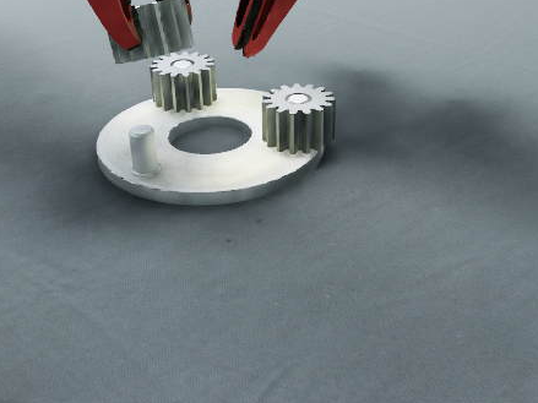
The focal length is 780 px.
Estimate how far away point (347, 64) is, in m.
0.572
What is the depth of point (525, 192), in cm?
41.2
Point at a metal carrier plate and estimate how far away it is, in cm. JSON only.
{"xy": [145, 140], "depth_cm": 42.4}
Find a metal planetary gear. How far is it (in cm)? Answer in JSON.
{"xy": [163, 30], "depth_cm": 38.4}
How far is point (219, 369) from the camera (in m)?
0.316
